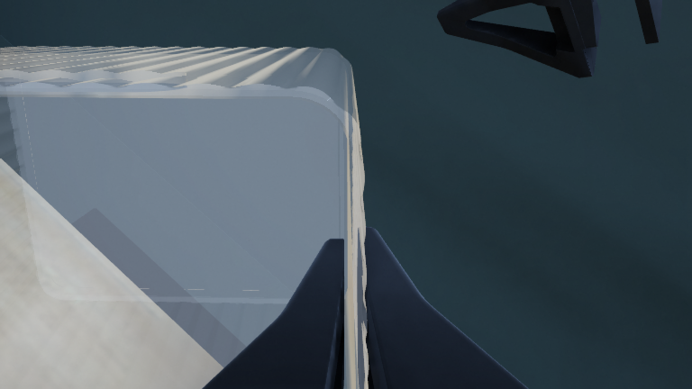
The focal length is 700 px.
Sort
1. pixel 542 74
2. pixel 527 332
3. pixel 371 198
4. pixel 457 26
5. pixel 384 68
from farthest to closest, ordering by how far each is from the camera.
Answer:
1. pixel 542 74
2. pixel 384 68
3. pixel 371 198
4. pixel 527 332
5. pixel 457 26

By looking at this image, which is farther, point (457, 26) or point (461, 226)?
point (461, 226)

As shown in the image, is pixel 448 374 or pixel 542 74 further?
pixel 542 74

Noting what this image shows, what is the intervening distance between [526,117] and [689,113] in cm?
39.5

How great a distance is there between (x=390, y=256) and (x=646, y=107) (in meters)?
1.523

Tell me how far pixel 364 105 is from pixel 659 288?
0.614 meters

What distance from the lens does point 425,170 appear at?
1260 mm

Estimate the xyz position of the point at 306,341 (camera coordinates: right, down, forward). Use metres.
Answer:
(-0.005, 0.018, 0.087)

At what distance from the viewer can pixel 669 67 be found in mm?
1578

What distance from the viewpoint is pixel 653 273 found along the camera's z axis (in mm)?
1237

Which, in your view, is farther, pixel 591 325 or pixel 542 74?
pixel 542 74

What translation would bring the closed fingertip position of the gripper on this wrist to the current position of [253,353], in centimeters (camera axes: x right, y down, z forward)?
(-1.2, 0.7, -4.7)

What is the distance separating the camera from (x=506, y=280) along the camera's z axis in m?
1.164

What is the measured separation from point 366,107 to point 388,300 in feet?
4.054

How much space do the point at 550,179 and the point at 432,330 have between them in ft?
4.210

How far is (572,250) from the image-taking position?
48.33 inches

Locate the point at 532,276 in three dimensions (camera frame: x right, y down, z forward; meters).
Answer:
(0.314, 0.138, 1.179)

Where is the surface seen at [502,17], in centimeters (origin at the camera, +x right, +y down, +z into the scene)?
(34.5, -39.1, 155.2)

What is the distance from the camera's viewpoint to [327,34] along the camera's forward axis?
1.404 meters

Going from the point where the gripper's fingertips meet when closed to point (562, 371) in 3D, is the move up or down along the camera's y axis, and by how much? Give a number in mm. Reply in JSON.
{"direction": "down", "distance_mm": 263}

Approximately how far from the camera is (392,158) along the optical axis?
1259 millimetres

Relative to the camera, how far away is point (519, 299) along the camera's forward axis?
1148mm

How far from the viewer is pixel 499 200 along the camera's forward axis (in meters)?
1.257

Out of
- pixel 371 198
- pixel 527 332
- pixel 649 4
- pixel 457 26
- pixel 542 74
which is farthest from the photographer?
pixel 542 74

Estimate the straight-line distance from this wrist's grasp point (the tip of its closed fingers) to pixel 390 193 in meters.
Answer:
1.087

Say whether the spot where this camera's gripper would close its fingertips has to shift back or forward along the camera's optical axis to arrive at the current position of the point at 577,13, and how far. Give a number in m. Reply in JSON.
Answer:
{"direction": "forward", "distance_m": 0.181}

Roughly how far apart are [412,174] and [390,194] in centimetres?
6.4
